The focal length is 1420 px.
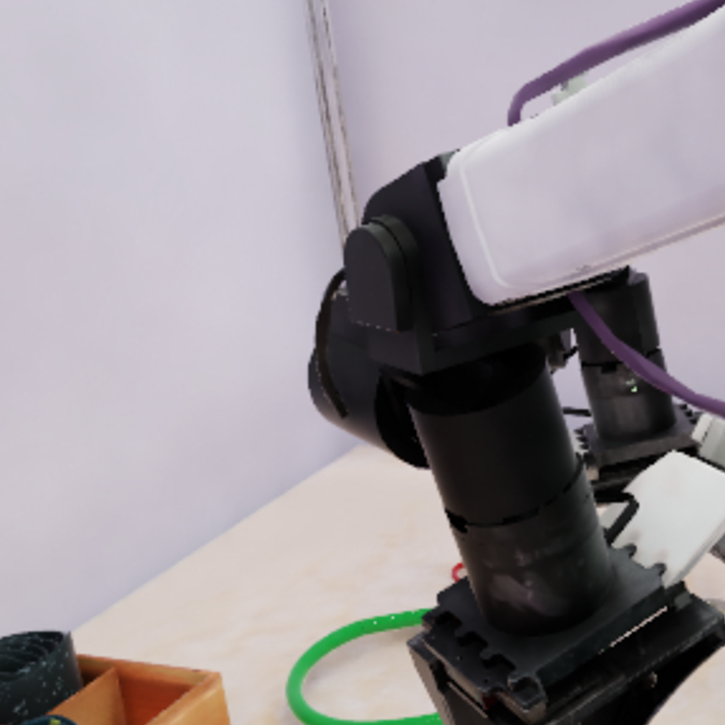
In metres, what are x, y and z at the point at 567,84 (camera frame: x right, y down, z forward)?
(0.064, -0.088, 0.441)

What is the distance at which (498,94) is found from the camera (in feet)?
4.634

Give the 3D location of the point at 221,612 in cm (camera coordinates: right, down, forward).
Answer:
(-11.4, 20.2, 116.7)

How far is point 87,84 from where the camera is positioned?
1215mm

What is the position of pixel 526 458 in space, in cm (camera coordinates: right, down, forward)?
(6.1, 3.5, 53.0)

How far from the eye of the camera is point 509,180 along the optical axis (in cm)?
45.6

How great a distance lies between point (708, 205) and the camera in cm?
38.6

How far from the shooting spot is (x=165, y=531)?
129.7cm

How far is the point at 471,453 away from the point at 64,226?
0.739 metres

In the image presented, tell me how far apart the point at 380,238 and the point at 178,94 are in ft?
2.825

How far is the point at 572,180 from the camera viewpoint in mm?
431

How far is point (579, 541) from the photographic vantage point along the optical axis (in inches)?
21.75

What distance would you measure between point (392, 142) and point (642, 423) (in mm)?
623

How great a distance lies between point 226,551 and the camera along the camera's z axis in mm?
1301

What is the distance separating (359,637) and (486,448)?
578 millimetres

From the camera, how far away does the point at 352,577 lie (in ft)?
3.912
